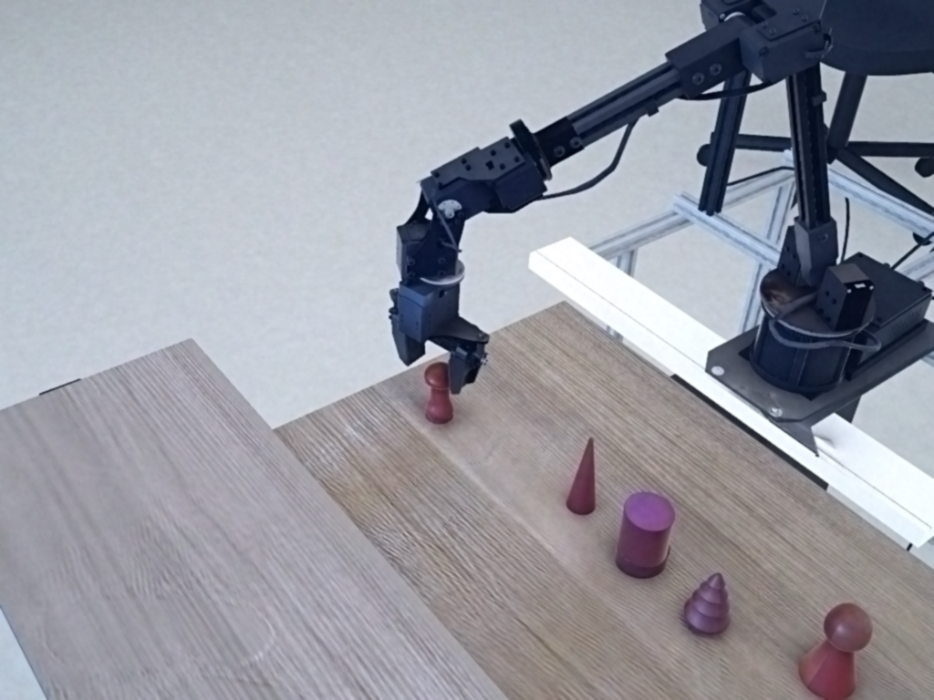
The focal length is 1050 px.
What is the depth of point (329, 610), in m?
0.609
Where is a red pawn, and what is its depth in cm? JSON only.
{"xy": [817, 671], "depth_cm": 72.0}
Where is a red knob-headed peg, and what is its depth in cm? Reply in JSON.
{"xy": [436, 412], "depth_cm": 91.5}
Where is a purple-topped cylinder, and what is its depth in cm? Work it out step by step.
Location: (638, 515)
Edge pixels: (638, 565), (653, 493)
Apparent span = sqrt((653 - 638)^2 + (565 - 493)^2) = 74 px
Real span: about 5.5 cm
Distance = focal length * real span / apparent span = 1050 * 5.5 / 74 = 78.0 cm
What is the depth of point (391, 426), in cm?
91.8
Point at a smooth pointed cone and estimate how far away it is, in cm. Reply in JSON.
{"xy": [584, 496], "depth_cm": 83.5}
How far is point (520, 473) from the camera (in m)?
0.880
